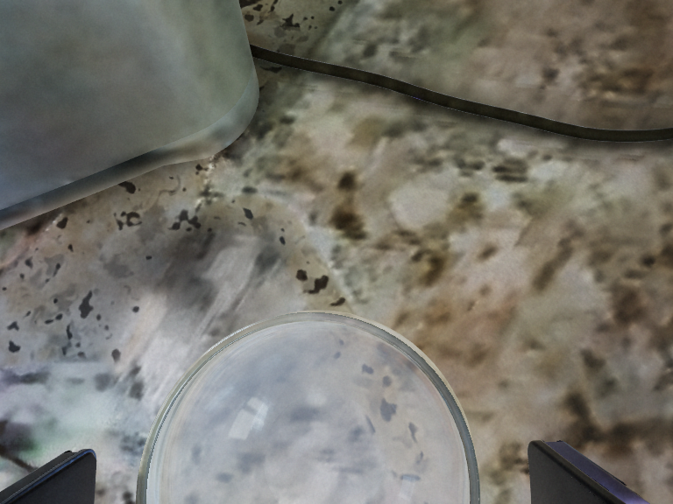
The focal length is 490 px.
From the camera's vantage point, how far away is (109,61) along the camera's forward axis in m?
0.152

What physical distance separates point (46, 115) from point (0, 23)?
3.6 cm

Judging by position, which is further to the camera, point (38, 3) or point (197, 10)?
point (197, 10)

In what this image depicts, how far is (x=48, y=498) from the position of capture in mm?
82

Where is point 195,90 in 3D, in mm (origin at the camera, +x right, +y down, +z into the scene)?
(-51, -59, 180)

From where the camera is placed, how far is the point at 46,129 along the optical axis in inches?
6.47

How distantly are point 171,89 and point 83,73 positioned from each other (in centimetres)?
2.9

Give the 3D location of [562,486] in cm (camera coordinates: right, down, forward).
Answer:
(3.8, 4.0, 8.3)

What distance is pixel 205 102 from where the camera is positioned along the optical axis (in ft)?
0.618

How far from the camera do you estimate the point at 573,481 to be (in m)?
0.079

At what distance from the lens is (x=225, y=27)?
0.568ft

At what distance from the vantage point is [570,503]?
80mm

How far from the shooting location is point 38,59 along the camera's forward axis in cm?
14.1

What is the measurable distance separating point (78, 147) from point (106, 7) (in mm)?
59

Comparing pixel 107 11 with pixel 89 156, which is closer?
pixel 107 11

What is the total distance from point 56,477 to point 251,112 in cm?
17.1
